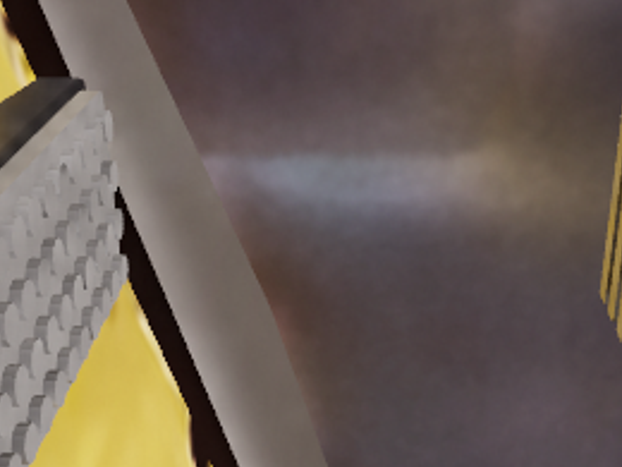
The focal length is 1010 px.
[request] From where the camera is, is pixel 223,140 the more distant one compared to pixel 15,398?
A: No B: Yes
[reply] B: Yes
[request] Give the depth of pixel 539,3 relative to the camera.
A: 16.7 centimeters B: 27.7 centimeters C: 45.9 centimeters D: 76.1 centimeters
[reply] B: 27.7 centimeters
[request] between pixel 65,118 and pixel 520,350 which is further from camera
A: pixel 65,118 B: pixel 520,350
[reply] B: pixel 520,350
